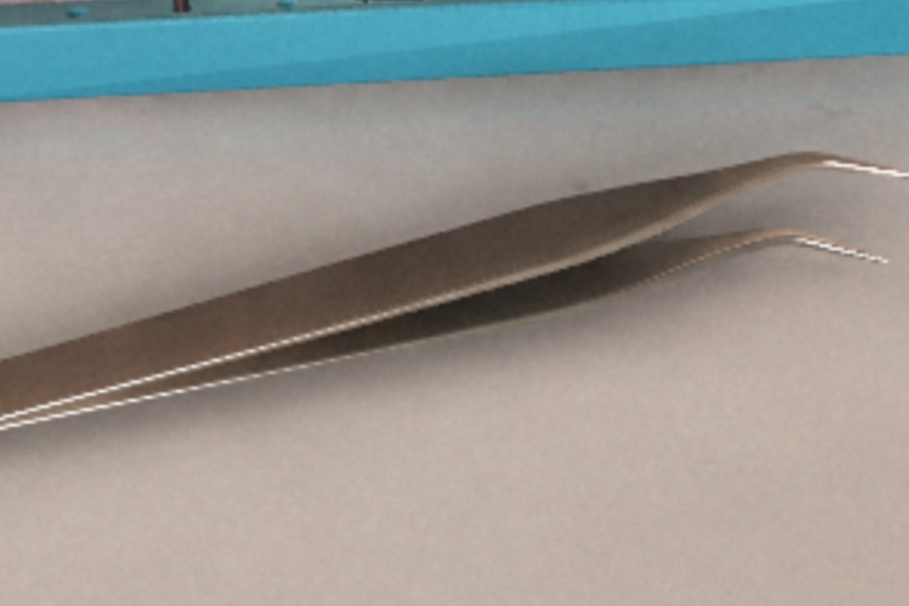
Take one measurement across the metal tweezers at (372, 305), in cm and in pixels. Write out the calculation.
Physical span ≈ 1.2 cm
Opposite edges: (362, 253), (382, 355)
Span in pixels = √((382 − 362)² + (355 − 253)²) = 104 px
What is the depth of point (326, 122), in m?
0.137
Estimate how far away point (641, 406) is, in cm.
9.9
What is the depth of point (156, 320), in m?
0.101
